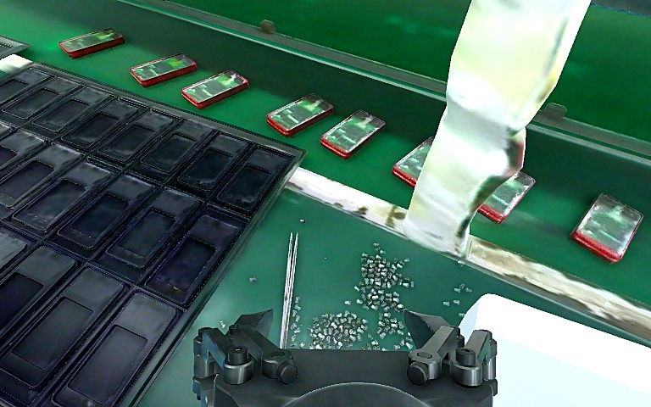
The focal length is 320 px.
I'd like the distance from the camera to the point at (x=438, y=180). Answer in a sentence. The estimated depth of the point at (x=438, y=180) from the camera is 13.1 in.
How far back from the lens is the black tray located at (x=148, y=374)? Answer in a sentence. The z-distance from the camera to the black tray located at (x=148, y=374) is 12.0 in.
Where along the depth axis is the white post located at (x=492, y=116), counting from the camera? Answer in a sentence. The camera sees the white post located at (x=492, y=116) at a depth of 10.5 in.
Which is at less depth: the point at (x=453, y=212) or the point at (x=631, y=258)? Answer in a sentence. Between the point at (x=453, y=212) and the point at (x=631, y=258), the lens is nearest to the point at (x=453, y=212).
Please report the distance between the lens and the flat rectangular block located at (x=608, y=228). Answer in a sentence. The distance from the camera to the flat rectangular block located at (x=608, y=228) is 18.2 in.
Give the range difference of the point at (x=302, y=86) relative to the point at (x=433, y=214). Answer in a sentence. The range offset of the point at (x=302, y=86) beyond the point at (x=433, y=214) is 11.5 in.
